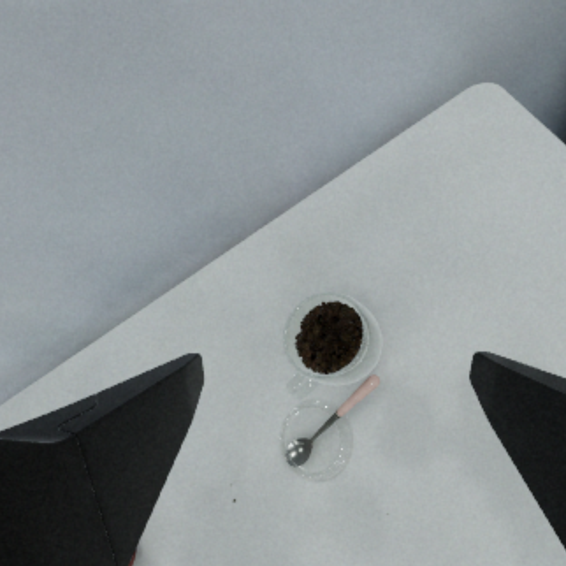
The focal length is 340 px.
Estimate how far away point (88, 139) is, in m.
0.34
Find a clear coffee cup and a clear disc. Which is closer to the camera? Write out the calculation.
Clear coffee cup: pixel (347, 375), depth ≈ 31.9 cm
Clear disc: pixel (296, 424), depth ≈ 40.2 cm
Compare the depths: 31.9 < 40.2
Answer: clear coffee cup
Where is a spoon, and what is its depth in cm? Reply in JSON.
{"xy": [297, 449], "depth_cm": 39.0}
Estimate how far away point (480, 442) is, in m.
0.32
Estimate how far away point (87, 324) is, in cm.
58.7
